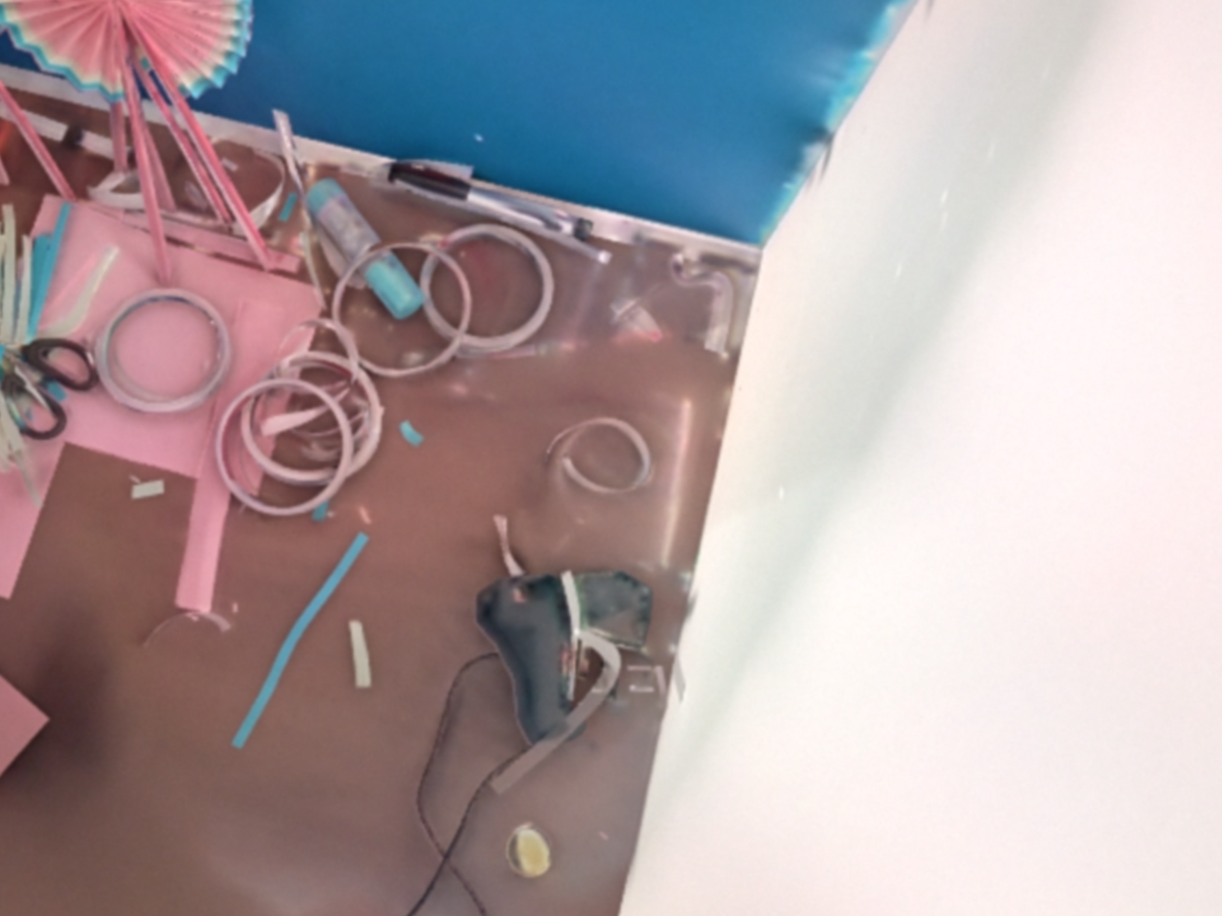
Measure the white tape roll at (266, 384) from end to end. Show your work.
Real size ~ 8.8 cm
Opposite edges: (236, 495), (332, 398)
Apparent size = sqrt((332 - 236)**2 + (495 - 398)**2) = 136 px
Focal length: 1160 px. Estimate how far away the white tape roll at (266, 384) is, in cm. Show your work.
Depth = focal length * real size / apparent size = 1160 * 8.8 / 136 = 75.1 cm
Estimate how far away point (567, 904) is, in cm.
69.2
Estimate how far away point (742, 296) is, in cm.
79.3
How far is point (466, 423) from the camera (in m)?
0.769
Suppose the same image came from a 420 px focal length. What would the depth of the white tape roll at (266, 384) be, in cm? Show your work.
Depth = focal length * real size / apparent size = 420 * 8.8 / 136 = 27.2 cm
